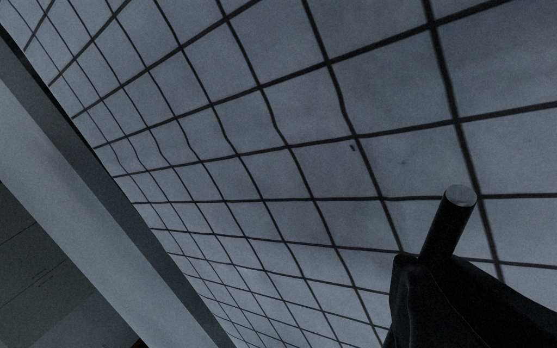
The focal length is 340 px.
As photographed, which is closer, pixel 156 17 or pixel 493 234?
pixel 493 234

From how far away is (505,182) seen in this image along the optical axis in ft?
0.462

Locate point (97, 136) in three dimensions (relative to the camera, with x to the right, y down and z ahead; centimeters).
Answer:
(-19.3, -4.0, 36.0)

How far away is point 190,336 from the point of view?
0.634m

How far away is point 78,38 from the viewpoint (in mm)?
272

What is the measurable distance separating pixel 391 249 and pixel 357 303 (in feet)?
0.242

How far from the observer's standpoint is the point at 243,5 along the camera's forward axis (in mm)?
165

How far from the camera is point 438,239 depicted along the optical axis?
97mm

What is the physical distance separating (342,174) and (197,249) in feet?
0.777

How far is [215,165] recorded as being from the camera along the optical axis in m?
0.260

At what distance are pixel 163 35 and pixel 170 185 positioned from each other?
152 mm

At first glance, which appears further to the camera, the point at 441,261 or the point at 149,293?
the point at 149,293

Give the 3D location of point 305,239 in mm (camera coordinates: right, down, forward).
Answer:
(19, 47, 245)

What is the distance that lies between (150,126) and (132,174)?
0.097 meters

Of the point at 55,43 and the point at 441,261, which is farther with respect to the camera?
the point at 55,43

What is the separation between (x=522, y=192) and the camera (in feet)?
0.456

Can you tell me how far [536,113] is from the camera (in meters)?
0.120
